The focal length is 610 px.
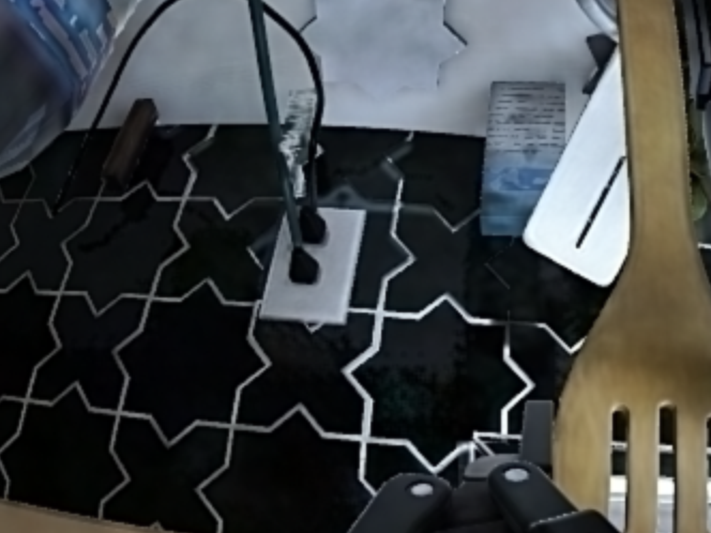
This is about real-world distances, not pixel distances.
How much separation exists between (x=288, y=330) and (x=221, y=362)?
0.062m

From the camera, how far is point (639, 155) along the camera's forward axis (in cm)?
17.9

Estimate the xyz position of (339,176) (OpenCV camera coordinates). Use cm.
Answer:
(-1.8, -8.6, 59.3)

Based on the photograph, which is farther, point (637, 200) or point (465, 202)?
point (465, 202)

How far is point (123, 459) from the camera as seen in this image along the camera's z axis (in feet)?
1.546

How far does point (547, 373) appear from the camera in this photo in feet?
1.532

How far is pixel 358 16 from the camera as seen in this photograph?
0.496m

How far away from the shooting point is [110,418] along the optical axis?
0.491 m

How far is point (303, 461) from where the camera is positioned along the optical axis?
1.486ft

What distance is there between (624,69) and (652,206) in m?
0.062

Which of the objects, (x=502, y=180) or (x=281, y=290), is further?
(x=281, y=290)

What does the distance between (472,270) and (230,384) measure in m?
0.226

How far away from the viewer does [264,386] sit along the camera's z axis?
48.9 cm

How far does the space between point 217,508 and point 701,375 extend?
1.289ft

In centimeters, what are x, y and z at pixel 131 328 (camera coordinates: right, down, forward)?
(-20.4, 4.7, 53.2)

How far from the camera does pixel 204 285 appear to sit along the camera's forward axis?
545 mm

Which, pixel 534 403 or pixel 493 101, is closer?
pixel 534 403
